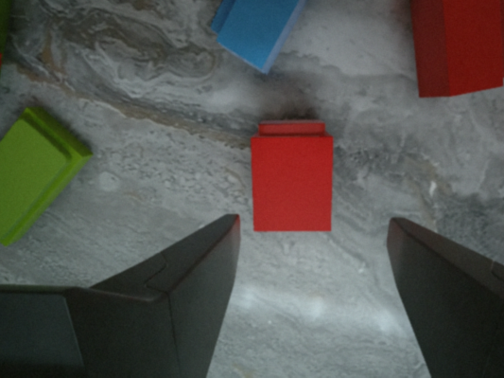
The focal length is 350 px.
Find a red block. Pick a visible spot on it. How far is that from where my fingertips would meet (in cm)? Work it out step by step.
Where the fingertips would meet: at (313, 231), depth ≈ 11.1 cm
Red block: at (280, 172), depth ≈ 13.6 cm
Forward = object depth − fingertip depth = 13.6 − 11.1 = 2.5 cm
Right of the fingertips ≈ -1.0 cm
Down from the fingertips ≈ -2.0 cm
Straight-line distance = √(forward² + right² + down²) = √(2.5² + (-1.0)² + (-2.0)²) = 3.4 cm
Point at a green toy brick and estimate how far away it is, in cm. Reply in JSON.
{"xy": [38, 155], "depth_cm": 15.5}
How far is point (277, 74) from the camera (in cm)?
15.7
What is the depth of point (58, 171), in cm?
15.8
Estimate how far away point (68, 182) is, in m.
0.172
